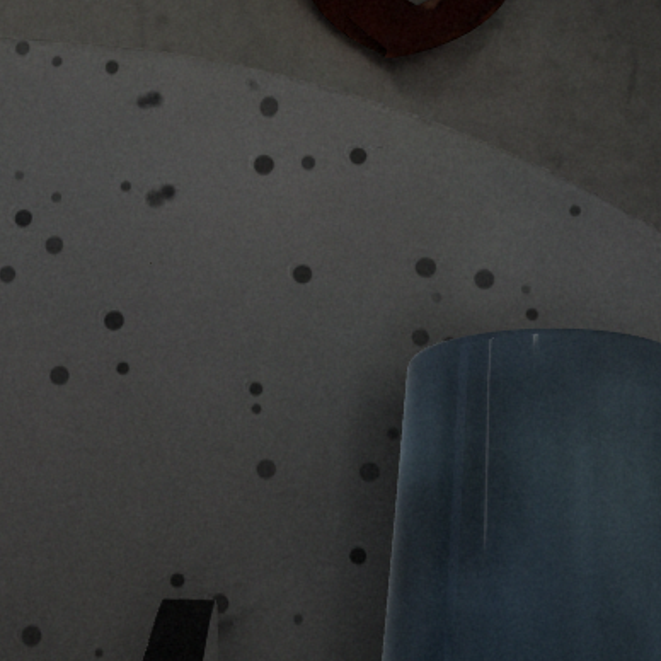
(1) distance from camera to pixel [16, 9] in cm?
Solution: 81cm
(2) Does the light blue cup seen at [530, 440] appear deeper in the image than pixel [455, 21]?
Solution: no
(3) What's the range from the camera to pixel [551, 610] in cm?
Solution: 14cm
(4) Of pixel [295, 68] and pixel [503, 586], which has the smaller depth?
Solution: pixel [503, 586]
